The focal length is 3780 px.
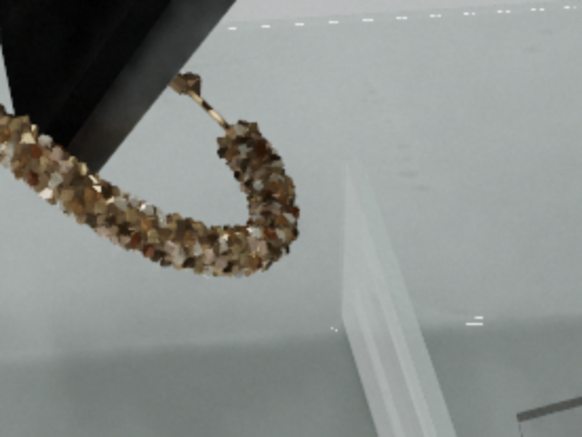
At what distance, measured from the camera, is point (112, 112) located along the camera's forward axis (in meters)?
0.387

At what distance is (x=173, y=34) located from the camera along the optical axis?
1.256ft

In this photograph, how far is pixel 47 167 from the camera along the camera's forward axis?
383mm

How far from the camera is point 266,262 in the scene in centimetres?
39.8

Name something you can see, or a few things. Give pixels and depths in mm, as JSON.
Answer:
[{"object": "gold hoop earring", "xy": [235, 245], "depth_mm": 392}]

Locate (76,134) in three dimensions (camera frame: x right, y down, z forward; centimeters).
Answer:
(-2.2, -0.9, 38.8)

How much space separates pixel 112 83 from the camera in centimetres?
38.6

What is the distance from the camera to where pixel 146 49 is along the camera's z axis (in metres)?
0.383

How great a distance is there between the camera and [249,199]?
0.412 metres

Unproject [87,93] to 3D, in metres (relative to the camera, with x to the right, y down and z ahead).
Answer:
(-0.021, -0.013, 0.386)

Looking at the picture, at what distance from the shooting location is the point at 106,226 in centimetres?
38.4
